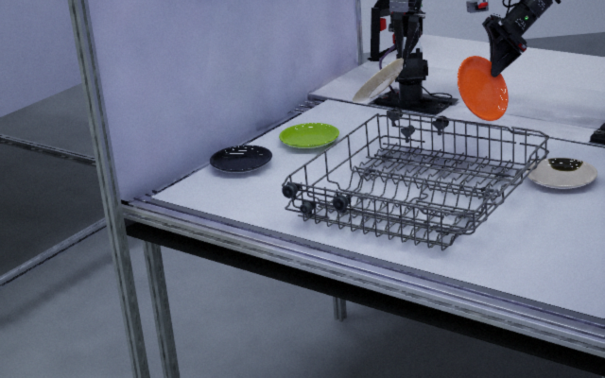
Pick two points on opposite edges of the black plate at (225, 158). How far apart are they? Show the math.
Real size ≈ 15.0 cm
Edges: (209, 161), (272, 156)
Size in pixels = sqrt((272 - 209)^2 + (161 - 156)^2) = 63 px
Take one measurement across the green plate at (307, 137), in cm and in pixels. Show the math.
Real size ≈ 15.0 cm
Edges: (279, 135), (338, 135)
Size in pixels = 338 - 279 = 59 px
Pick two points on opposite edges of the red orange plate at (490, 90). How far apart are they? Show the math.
Real size ≈ 15.1 cm
Edges: (467, 57), (498, 118)
Size in pixels = sqrt((498 - 467)^2 + (118 - 57)^2) = 68 px
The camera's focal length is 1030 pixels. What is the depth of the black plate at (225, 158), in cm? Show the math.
Depth = focal length * real size / size in pixels = 1030 * 15.0 / 63 = 245.2 cm
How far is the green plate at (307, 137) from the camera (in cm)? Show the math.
Depth = focal length * real size / size in pixels = 1030 * 15.0 / 59 = 261.9 cm
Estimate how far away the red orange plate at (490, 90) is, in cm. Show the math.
Depth = focal length * real size / size in pixels = 1030 * 15.1 / 68 = 228.7 cm
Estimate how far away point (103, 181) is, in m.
2.297
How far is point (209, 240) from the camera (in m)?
2.215
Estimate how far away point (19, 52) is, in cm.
314.5
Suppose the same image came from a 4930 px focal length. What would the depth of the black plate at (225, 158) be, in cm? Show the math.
Depth = focal length * real size / size in pixels = 4930 * 15.0 / 63 = 1173.8 cm
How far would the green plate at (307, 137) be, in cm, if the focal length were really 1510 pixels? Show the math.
Depth = focal length * real size / size in pixels = 1510 * 15.0 / 59 = 383.9 cm
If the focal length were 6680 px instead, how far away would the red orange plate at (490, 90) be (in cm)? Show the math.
Depth = focal length * real size / size in pixels = 6680 * 15.1 / 68 = 1483.4 cm
